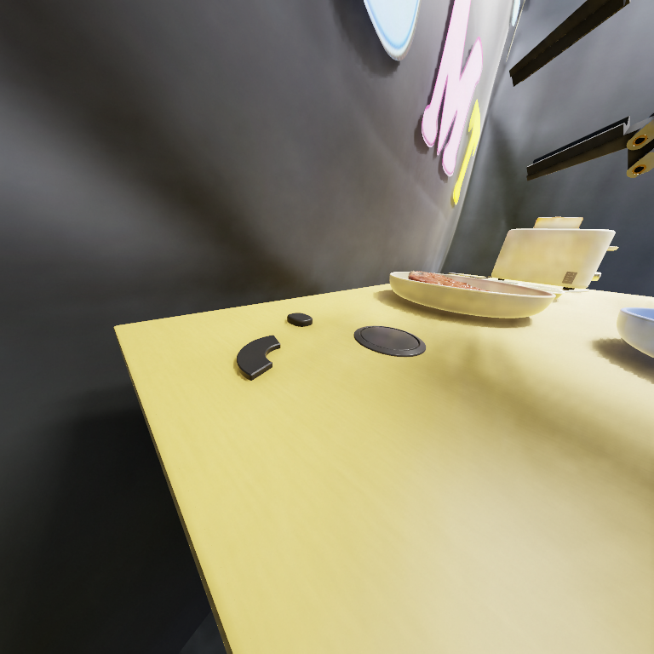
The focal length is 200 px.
Q: Pick the farther one: the white toaster at (583, 255) or the spot at (423, 75).
A: Farther: the white toaster at (583, 255)
Q: Camera-to-toast slice at (544, 221) range (centimetres)?
A: The depth is 62.4 centimeters.
Q: How far from the camera would you say the beige food plate at (479, 301) is (centimetres)?
A: I'd say 22.6 centimeters.
